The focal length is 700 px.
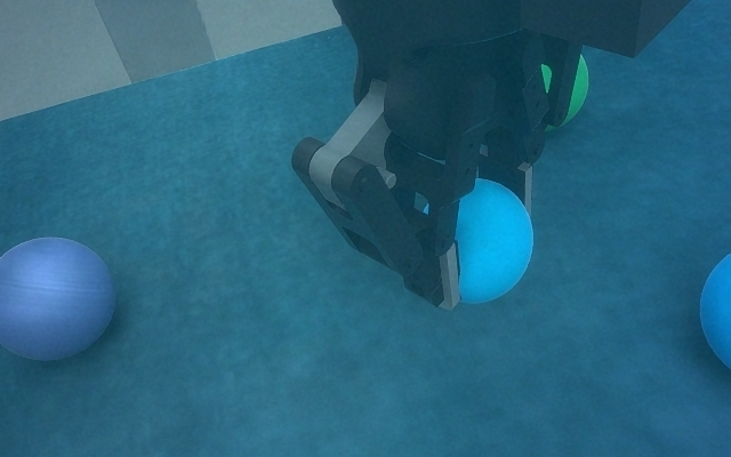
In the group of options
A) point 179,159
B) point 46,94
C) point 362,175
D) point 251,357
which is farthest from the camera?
point 46,94

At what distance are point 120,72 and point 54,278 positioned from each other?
1.797 m

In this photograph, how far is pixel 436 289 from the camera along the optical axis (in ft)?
0.881

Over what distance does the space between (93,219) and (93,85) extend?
5.470 ft

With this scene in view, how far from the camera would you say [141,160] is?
48.6 cm

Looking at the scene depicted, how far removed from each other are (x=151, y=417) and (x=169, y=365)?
30 mm

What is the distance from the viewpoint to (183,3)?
680 mm

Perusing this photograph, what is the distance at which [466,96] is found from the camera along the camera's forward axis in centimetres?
20.9

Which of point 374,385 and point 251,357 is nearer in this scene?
point 374,385

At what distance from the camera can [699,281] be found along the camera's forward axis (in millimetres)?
348

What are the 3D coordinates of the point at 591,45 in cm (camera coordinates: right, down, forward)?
(4.4, -3.6, 13.6)

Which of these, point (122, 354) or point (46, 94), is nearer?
point (122, 354)

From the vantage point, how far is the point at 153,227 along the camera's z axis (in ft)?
1.430

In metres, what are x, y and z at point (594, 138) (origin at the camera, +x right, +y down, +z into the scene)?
(0.142, -0.056, 0.432)

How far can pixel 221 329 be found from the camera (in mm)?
373

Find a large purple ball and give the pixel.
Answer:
(43, 299)

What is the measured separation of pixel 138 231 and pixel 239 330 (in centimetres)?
11.3

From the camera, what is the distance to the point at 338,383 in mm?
339
